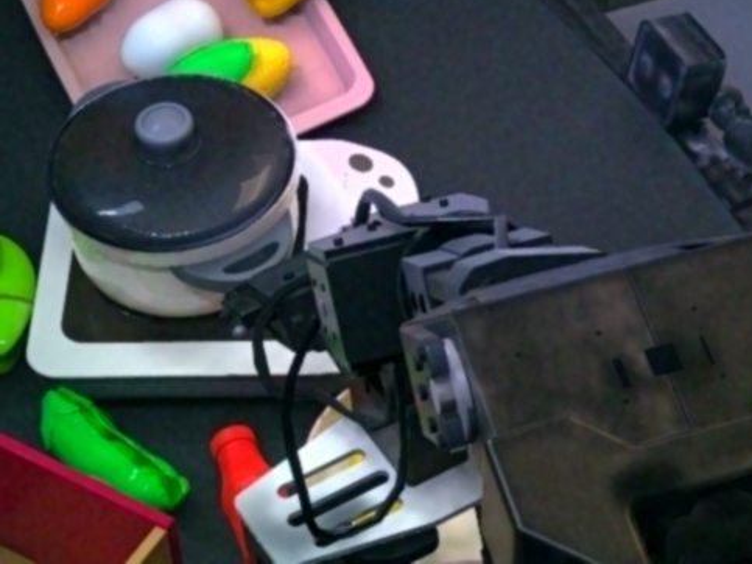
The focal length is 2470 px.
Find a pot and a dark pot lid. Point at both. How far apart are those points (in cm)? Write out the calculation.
Pot: pixel (187, 289), depth: about 114.4 cm
Dark pot lid: pixel (142, 139), depth: about 113.3 cm
Difference across the image: about 7.1 cm
Depth difference = 114.4 - 113.3 = 1.1 cm
Total distance = sqrt(difference across the image^2 + depth difference^2) = sqrt(7.1^2 + 1.1^2) = 7.2 cm
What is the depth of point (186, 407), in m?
1.180
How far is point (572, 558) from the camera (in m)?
0.544
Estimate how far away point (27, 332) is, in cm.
121.4
